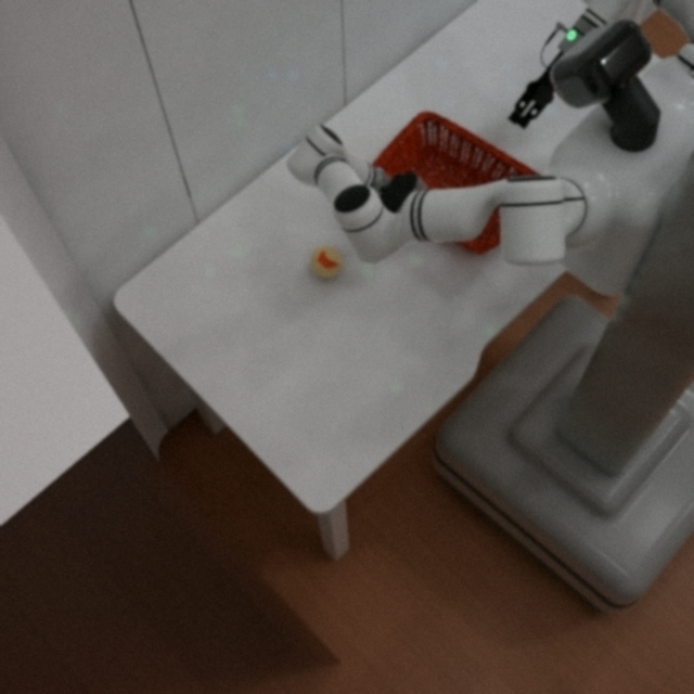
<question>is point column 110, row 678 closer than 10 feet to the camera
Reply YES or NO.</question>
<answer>YES</answer>
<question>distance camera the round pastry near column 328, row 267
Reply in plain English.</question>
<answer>In camera coordinates, the round pastry near column 328, row 267 has a depth of 6.2 feet.</answer>
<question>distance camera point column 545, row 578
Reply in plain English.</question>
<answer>From the viewpoint of this photo, point column 545, row 578 is 8.0 feet away.</answer>
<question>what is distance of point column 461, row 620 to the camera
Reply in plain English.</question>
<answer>The distance from the camera to point column 461, row 620 is 7.9 feet.</answer>
